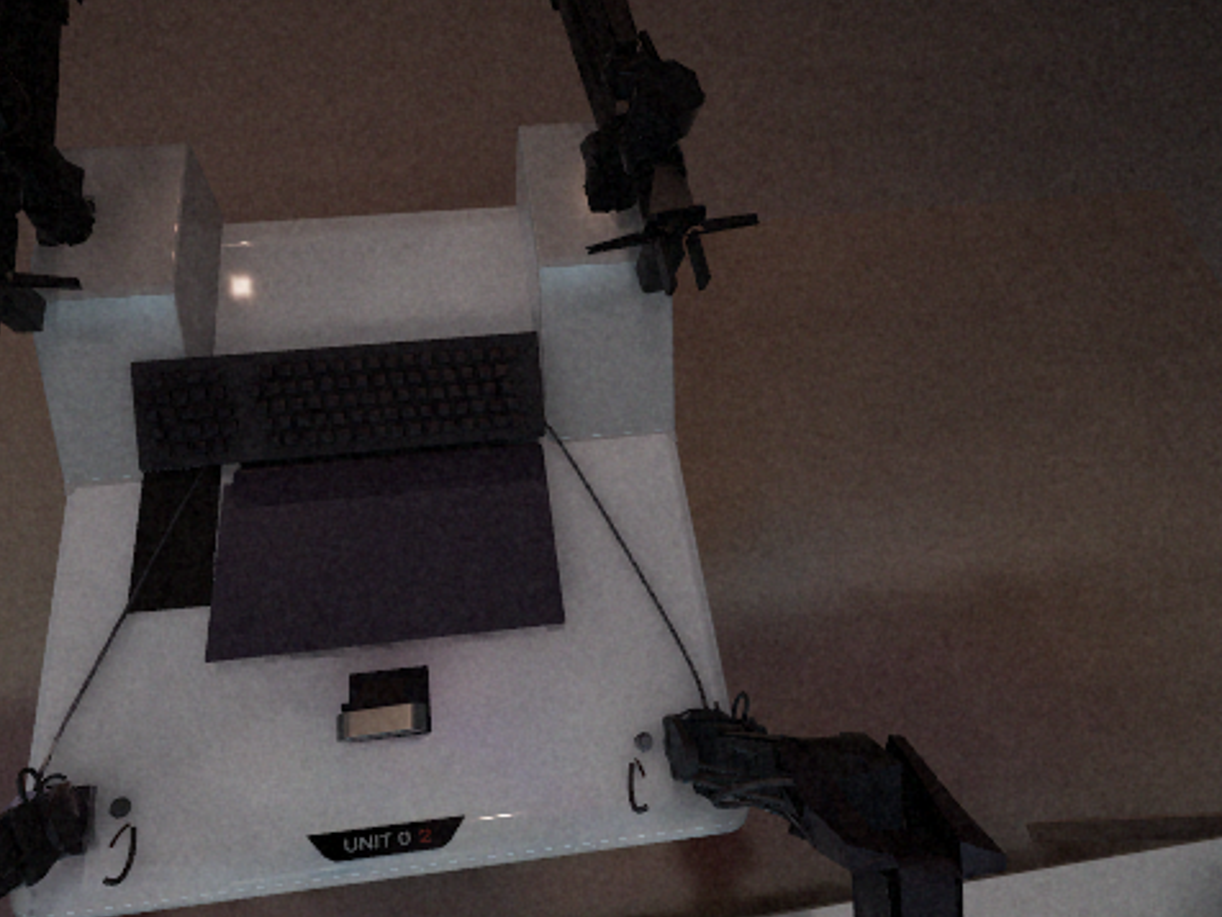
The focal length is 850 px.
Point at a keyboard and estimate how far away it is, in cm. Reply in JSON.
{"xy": [250, 427], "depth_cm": 92.0}
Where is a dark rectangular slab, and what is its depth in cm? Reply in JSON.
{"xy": [306, 558], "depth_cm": 89.3}
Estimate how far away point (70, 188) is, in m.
0.857
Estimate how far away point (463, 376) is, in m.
0.937
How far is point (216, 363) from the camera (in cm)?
91.7
